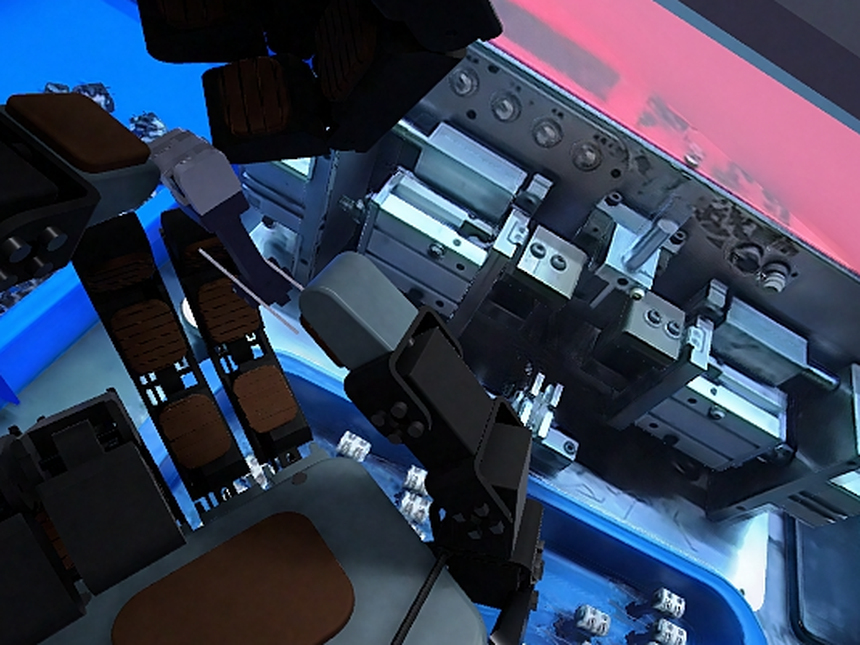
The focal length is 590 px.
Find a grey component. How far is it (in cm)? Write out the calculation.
Pixel: (179, 164)
Endpoints: (169, 130), (281, 321)
Size in the image = √((281 - 169)² + (321 - 130)²) = 221 px
Actual size ≈ 5.1 cm
Distance from the camera = focal length × actual size / size in the image = 590 × 5.1 / 221 = 13.6 cm
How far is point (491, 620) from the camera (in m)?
0.38
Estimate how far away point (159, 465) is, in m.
0.30
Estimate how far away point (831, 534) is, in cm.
51.2
